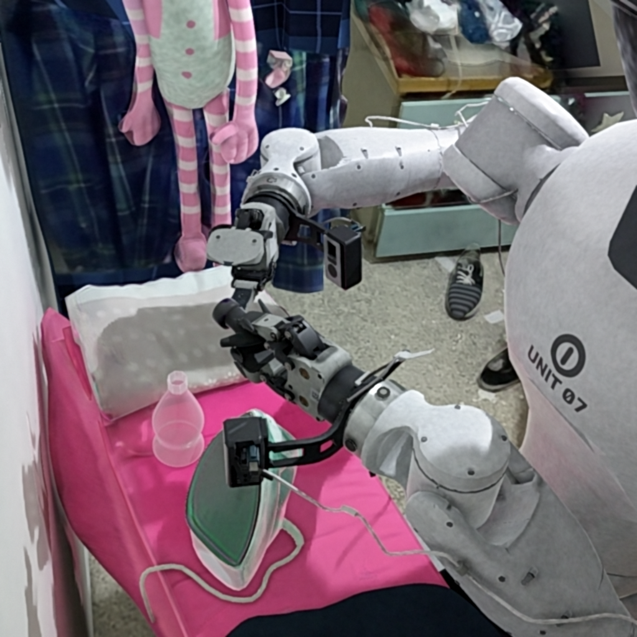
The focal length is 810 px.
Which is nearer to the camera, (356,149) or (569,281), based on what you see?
(569,281)

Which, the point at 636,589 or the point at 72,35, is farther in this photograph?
the point at 72,35

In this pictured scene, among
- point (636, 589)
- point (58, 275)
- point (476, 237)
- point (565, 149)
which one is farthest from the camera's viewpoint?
point (476, 237)

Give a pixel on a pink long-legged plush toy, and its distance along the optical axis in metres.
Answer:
(196,30), 1.087 metres

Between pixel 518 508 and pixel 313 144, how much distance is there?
520 millimetres

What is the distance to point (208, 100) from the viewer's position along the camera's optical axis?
1213mm

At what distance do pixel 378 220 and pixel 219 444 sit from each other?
5.338 feet

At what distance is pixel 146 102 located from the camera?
1.209 m

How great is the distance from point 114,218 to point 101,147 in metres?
0.140

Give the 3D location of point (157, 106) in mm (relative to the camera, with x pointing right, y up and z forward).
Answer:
(-247, 326, 1244)

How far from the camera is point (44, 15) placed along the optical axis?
114.3 centimetres

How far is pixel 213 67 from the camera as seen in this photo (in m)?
1.149

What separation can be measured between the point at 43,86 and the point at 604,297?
92.3cm

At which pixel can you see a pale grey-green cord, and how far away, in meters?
(297, 533), 1.013 meters

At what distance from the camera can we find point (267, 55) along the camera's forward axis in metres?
1.281

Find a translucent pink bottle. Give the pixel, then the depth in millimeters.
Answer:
[181,438], 1030 millimeters

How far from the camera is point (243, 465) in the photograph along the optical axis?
0.703 meters

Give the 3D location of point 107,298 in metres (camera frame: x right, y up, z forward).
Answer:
(-0.310, 0.029, 1.189)

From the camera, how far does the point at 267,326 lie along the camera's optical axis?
758 mm

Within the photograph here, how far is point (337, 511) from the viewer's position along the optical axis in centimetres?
71.1
